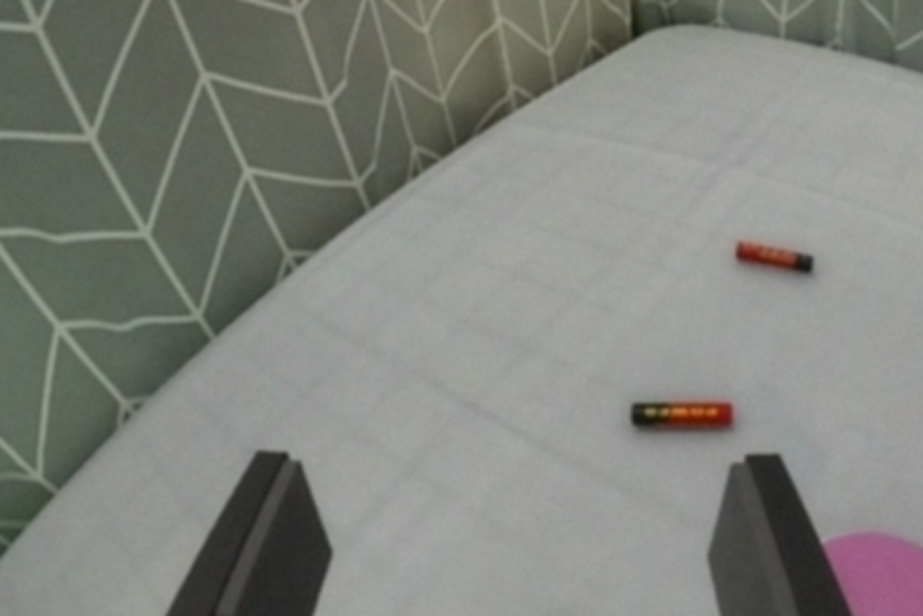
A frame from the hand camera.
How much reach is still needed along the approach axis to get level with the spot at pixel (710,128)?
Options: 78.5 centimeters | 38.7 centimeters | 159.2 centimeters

38.7 centimeters

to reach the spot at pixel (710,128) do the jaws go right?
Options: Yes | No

Yes

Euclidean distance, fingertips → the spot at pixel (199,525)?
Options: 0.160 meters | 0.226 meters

0.226 meters

